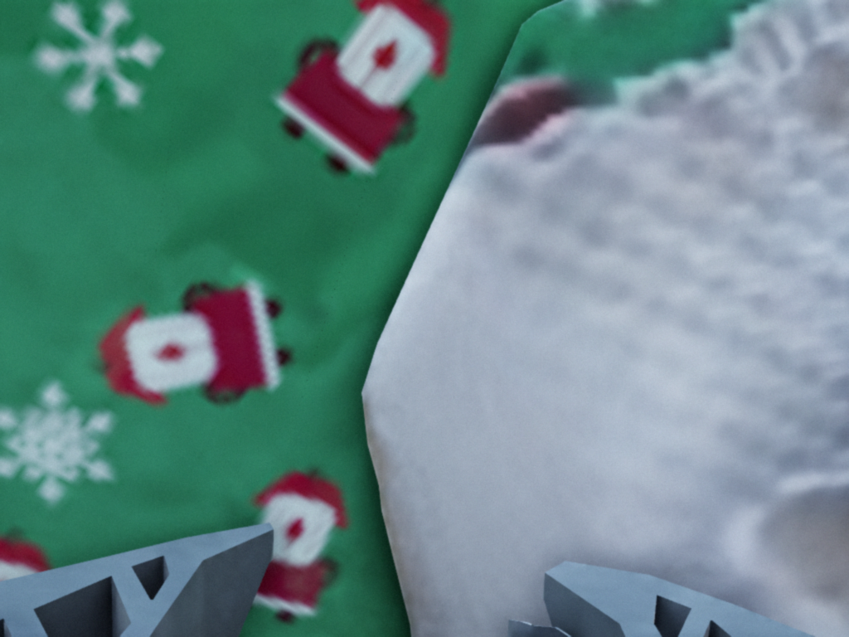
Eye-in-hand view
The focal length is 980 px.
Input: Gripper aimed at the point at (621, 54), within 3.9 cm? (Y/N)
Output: N
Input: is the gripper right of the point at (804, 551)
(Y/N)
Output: N
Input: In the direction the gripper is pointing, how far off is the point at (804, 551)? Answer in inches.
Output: 0.6 in.
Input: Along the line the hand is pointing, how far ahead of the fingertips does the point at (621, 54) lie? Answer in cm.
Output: About 0.8 cm.
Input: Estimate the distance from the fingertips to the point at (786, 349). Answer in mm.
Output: About 59 mm straight-line.
